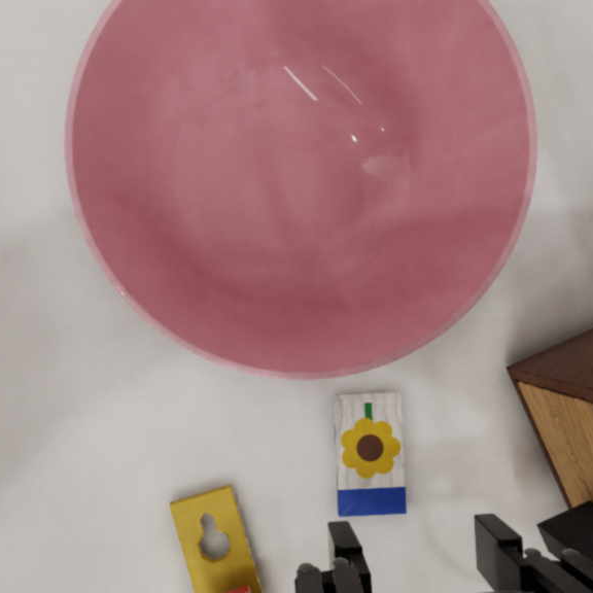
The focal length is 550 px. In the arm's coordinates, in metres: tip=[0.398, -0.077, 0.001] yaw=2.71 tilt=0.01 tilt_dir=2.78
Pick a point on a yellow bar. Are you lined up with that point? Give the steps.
Yellow bar: pixel (184, 512)
Where the gripper would land: (369, 483)
Offset right in the picture ~ -0.082 m
Offset up in the picture ~ -0.008 m
Picture right, in the arm's axes = (cos(yaw), sin(yaw)) = (cos(2.71), sin(2.71)) = (-0.908, 0.418)
Picture up, in the arm's axes = (-sin(yaw), cos(yaw)) = (-0.418, -0.908)
Move = offset right * picture right + offset up * picture up = -0.082 * (-0.908, 0.418) + (-0.008) * (-0.418, -0.908) = (0.078, -0.027) m
Goal = tip + move = (0.398, -0.077) + (0.078, -0.027) = (0.476, -0.104) m
Length of the move = sqrt(0.078**2 + (-0.027)**2) = 0.083 m
Lined up (within 0.02 m)? 0.083 >= 0.02, so no
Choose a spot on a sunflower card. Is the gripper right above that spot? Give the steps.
Sunflower card: pixel (381, 441)
Where the gripper would land: (369, 483)
Offset right in the picture ~ 0.006 m
Offset up in the picture ~ 0.018 m
Picture right, in the arm's axes = (cos(yaw), sin(yaw)) = (cos(2.71), sin(2.71)) = (-0.908, 0.418)
Picture up, in the arm's axes = (-sin(yaw), cos(yaw)) = (-0.418, -0.908)
Move = offset right * picture right + offset up * picture up = 0.006 * (-0.908, 0.418) + 0.018 * (-0.418, -0.908) = (-0.013, -0.014) m
Goal = tip + move = (0.398, -0.077) + (-0.013, -0.014) = (0.385, -0.091) m
Length of the move = sqrt((-0.013)**2 + (-0.014)**2) = 0.019 m
Lined up (within 0.02 m)? 0.019 < 0.02, so yes
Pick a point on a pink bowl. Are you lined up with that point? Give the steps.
Pink bowl: pixel (368, 224)
Where the gripper would land: (369, 483)
Offset right in the picture ~ 0.003 m
Offset up in the picture ~ 0.114 m
Picture right, in the arm's axes = (cos(yaw), sin(yaw)) = (cos(2.71), sin(2.71)) = (-0.908, 0.418)
Picture up, in the arm's axes = (-sin(yaw), cos(yaw)) = (-0.418, -0.908)
Move = offset right * picture right + offset up * picture up = 0.003 * (-0.908, 0.418) + 0.114 * (-0.418, -0.908) = (-0.050, -0.102) m
Goal = tip + move = (0.398, -0.077) + (-0.050, -0.102) = (0.348, -0.179) m
Length of the move = sqrt((-0.050)**2 + (-0.102)**2) = 0.114 m
Lined up (within 0.02 m)? 0.114 >= 0.02, so no
